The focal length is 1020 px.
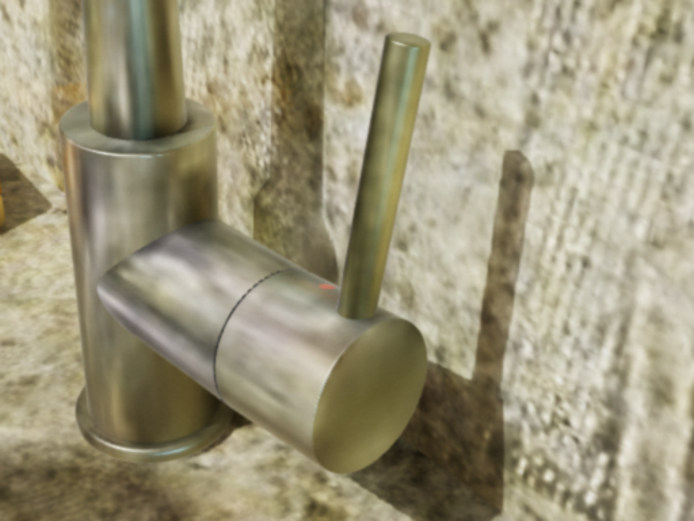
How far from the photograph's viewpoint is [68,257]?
426 millimetres

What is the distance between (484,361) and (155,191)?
10.6 cm

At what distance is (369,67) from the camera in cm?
29.3

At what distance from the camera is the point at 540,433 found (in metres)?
0.29

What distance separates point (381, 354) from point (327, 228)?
88 mm

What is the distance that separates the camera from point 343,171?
0.32m

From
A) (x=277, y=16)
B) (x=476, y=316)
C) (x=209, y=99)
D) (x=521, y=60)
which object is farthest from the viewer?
(x=209, y=99)

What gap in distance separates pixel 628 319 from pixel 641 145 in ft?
0.15

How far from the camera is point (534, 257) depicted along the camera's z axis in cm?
27.0

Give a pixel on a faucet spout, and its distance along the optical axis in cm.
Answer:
(149, 2), 26.2 cm

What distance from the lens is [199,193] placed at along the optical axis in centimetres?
28.9

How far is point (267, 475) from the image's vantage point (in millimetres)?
323

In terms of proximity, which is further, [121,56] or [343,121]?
[343,121]

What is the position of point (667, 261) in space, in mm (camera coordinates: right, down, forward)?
(76, 0, 239)

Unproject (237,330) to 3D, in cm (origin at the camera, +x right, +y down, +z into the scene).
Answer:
(-2.8, 1.8, 26.0)

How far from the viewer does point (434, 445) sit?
32.9cm

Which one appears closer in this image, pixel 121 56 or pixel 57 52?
pixel 121 56

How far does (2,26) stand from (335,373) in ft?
0.98
